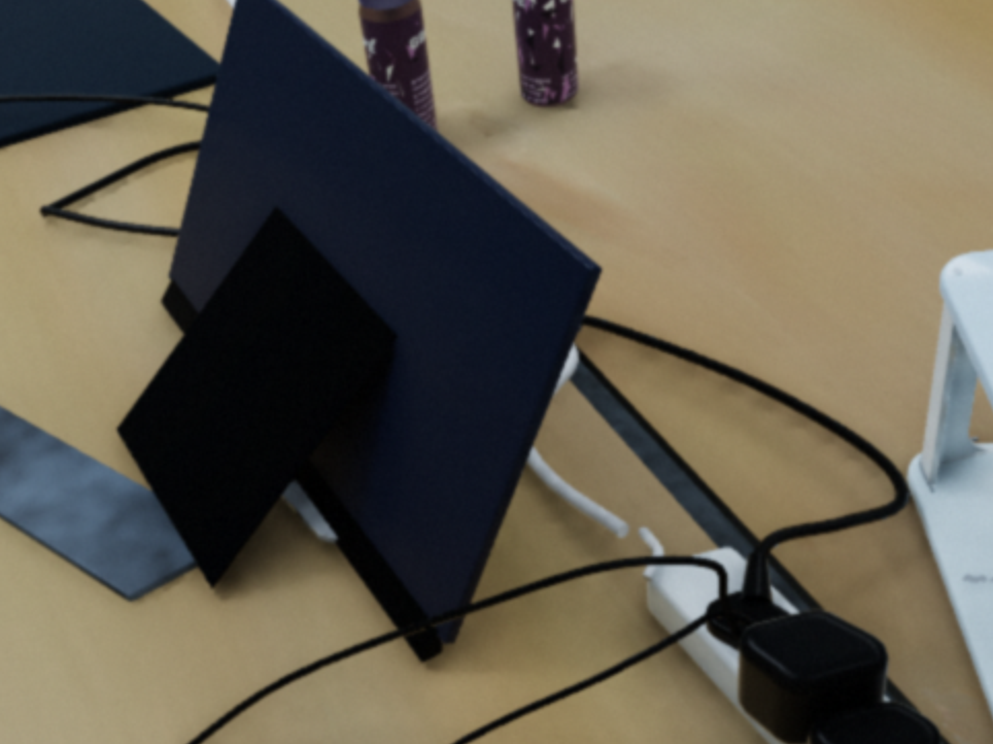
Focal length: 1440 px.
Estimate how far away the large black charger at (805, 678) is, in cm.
63.2
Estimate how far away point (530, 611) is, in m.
0.800
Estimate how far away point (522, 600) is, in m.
0.807
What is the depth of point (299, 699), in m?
0.779
